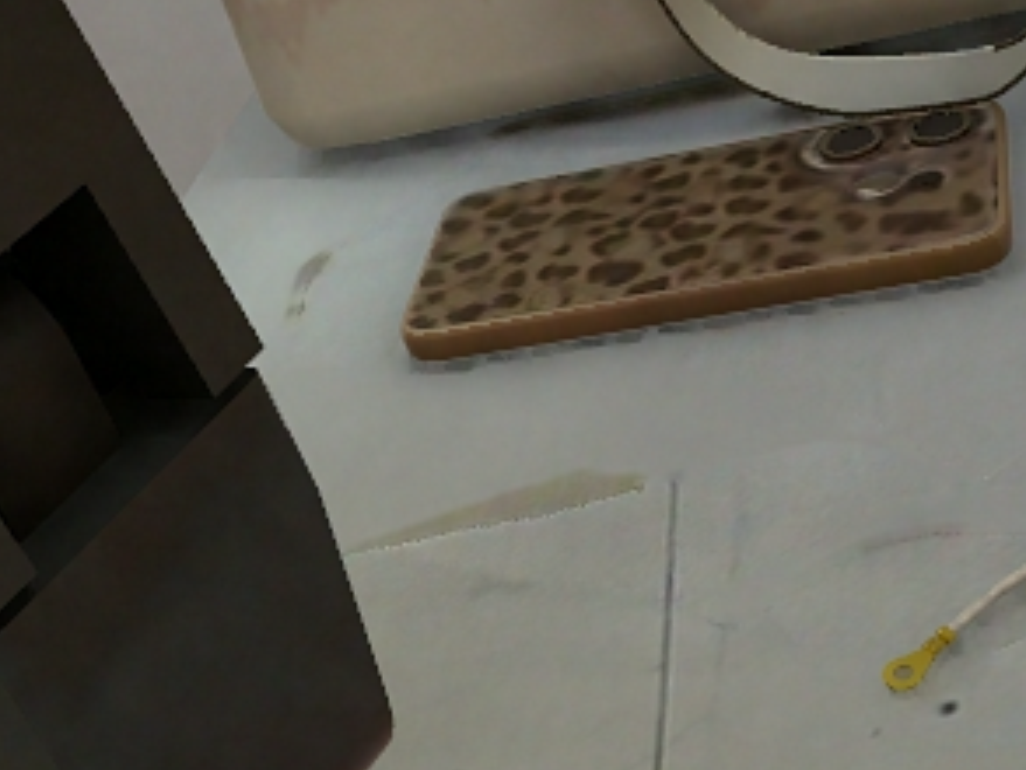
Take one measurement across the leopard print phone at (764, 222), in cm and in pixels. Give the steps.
Actual span ≈ 15.1 cm
Endpoints: (416, 280), (1011, 181)
Span in pixels = √((1011 − 416)² + (280 − 181)²) = 603 px
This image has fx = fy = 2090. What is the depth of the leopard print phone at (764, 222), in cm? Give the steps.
Depth = focal length × actual span / span in pixels = 2090 × 15.1 / 603 = 52.3 cm
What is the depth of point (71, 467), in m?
0.182
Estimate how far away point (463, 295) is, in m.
0.521
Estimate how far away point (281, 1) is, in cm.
59.3
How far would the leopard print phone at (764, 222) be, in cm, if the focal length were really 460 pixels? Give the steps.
Depth = focal length × actual span / span in pixels = 460 × 15.1 / 603 = 11.5 cm
